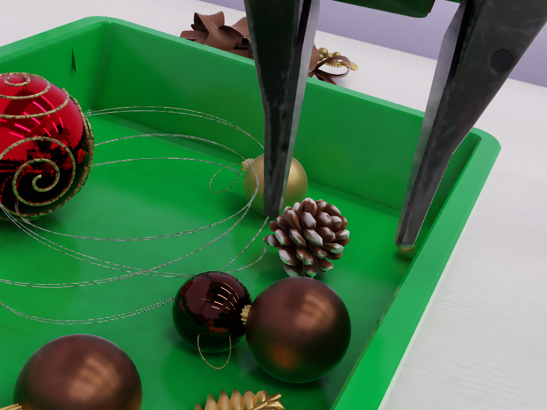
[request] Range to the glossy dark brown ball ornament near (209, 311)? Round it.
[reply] about 35cm
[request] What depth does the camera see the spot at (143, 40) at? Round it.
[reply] about 54cm
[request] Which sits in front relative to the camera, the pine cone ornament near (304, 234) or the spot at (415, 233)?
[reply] the spot at (415, 233)
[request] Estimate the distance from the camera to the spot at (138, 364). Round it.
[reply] about 35cm
